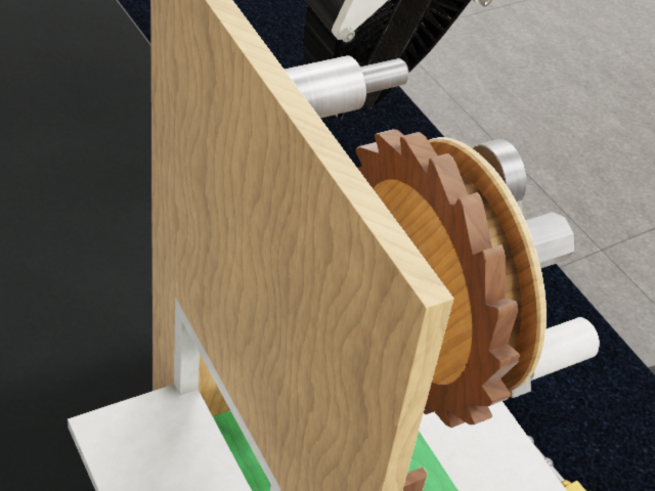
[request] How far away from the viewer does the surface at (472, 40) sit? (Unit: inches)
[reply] 84.3 in
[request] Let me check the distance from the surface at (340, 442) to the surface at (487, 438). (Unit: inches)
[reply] 10.6 in
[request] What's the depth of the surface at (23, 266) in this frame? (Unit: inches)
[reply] 26.5 in
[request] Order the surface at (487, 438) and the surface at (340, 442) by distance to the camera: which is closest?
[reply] The surface at (340, 442)
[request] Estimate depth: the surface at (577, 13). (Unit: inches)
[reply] 88.3 in
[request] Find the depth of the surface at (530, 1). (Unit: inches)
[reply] 88.8 in
